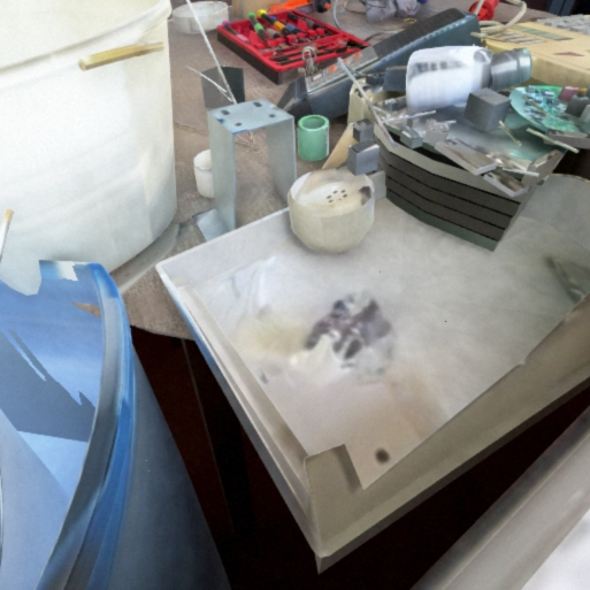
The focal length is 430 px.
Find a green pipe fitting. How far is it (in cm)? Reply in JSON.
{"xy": [319, 147], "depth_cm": 38.8}
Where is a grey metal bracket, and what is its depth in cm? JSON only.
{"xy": [248, 114], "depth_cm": 29.4}
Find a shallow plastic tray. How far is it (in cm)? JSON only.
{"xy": [370, 353], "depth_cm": 24.3}
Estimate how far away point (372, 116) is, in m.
0.374
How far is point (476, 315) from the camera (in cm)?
25.5
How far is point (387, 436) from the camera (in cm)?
21.0
